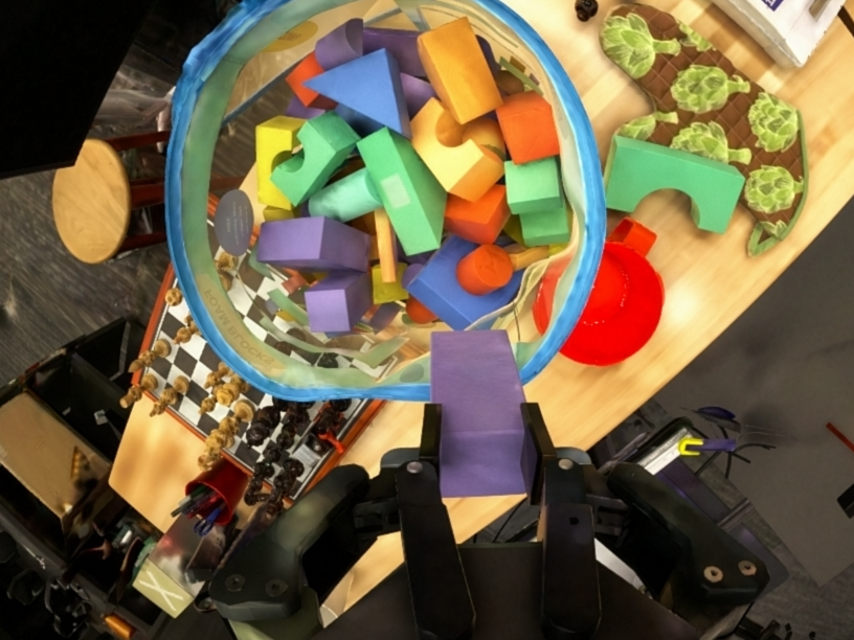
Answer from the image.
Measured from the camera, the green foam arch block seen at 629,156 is 0.426 m away.
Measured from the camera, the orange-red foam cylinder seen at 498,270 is 0.370 m away.
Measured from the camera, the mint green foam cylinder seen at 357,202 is 0.357 m away.
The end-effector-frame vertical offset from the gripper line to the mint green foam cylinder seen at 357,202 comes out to 0.068 m up.
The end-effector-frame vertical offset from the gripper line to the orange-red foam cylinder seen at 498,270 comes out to 0.013 m up.
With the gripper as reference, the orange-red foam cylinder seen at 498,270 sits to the right.
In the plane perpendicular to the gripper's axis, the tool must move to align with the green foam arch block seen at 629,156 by 0.171 m right and 0.115 m up.
